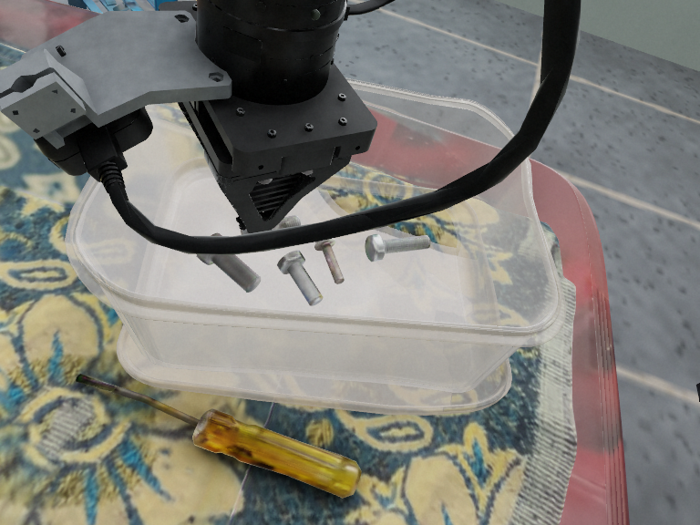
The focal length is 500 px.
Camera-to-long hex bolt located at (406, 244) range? The depth is 13.0 in.
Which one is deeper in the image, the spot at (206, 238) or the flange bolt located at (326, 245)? I'd go with the flange bolt located at (326, 245).
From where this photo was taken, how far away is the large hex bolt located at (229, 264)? About 11.5 in.
